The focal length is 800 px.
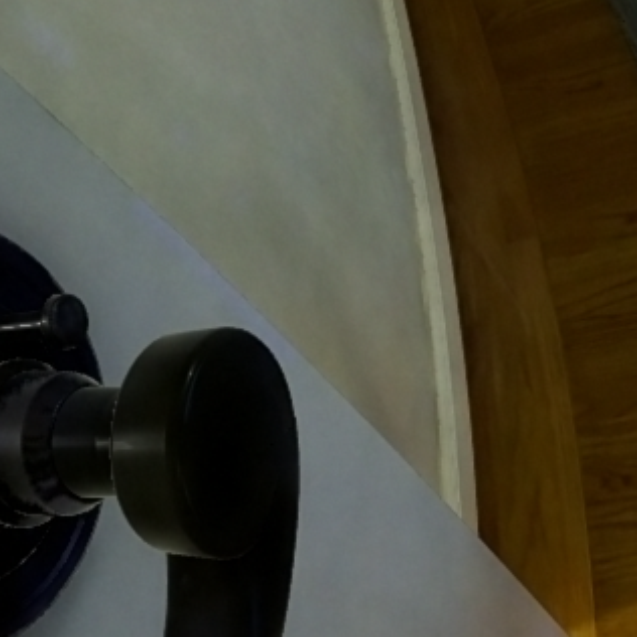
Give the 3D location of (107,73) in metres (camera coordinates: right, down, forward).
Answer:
(-0.120, -0.146, 0.445)

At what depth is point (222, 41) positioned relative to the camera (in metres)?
0.624

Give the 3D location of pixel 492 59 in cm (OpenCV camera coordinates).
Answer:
(32.0, -45.7, 135.8)

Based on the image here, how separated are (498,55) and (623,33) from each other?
22.9 cm

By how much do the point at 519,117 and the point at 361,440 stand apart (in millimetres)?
1138

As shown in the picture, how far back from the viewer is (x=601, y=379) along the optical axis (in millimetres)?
1009

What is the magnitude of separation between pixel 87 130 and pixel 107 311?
0.298 m

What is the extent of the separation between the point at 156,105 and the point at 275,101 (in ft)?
0.737

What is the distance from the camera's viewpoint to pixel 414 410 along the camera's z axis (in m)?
0.858

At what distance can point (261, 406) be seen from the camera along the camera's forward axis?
0.085 m

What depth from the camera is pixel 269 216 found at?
61.2 cm

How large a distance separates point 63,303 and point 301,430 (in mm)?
113

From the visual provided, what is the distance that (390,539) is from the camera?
26.1 cm

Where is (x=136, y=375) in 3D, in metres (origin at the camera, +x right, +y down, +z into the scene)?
(-0.018, 0.006, 0.079)

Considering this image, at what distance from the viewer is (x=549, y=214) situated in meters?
1.162

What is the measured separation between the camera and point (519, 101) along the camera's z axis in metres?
1.288

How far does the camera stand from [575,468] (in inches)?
38.15
